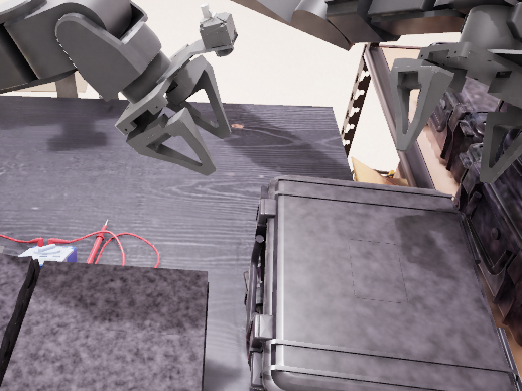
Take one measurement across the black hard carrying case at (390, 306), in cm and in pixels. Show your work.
Actual size ≈ 22.5 cm
Edges: (247, 306), (489, 306)
Size in pixels = 489 − 247 = 242 px
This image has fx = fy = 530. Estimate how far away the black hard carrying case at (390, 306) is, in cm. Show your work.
Distance from the camera = focal length × actual size / size in pixels = 530 × 22.5 / 242 = 49.3 cm
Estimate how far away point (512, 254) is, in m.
0.611
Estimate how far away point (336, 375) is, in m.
0.426
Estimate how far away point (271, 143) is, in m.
1.044
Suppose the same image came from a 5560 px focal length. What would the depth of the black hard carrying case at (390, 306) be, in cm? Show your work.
Distance from the camera = focal length × actual size / size in pixels = 5560 × 22.5 / 242 = 516.9 cm
